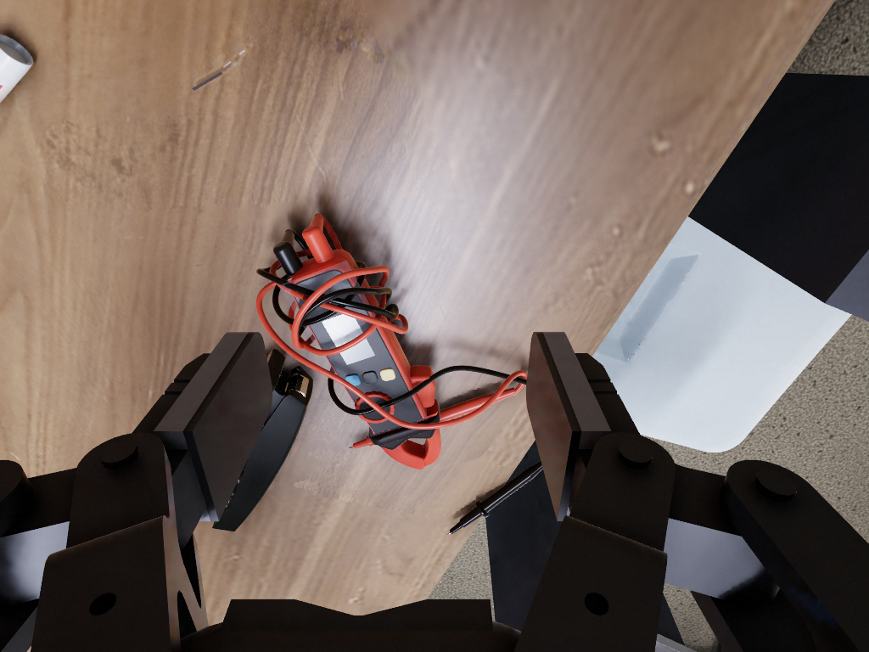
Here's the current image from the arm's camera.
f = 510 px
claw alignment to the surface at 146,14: Left by 13.8 cm, up by 8.1 cm
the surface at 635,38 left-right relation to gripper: Right
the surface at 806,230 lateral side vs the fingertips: Right
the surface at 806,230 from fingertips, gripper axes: Right by 27.6 cm, down by 4.9 cm, forward by 25.0 cm
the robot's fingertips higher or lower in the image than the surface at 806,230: Lower
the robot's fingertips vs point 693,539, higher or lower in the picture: Higher
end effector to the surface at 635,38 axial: 19.9 cm
